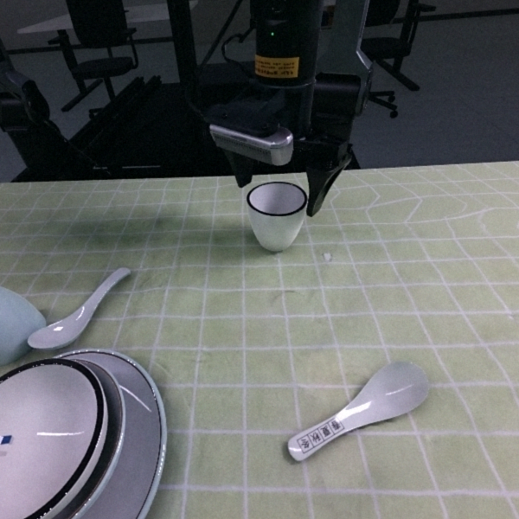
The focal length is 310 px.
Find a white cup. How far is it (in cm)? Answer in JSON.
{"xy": [282, 221], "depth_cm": 36.7}
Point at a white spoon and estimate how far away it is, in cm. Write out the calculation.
Location: (382, 395)
Edges: (293, 457), (423, 370)
Apparent size = √((423 - 293)² + (457 - 370)²) = 156 px
Physical size ≈ 13.2 cm
Distance = focal length · physical size / apparent size = 310 · 13.2 / 156 = 26.2 cm
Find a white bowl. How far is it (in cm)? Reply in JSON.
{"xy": [14, 482], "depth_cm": 23.0}
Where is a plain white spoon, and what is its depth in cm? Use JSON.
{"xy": [75, 323], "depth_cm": 36.1}
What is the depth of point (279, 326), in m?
0.340
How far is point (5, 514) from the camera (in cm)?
20.9
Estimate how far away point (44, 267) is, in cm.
44.1
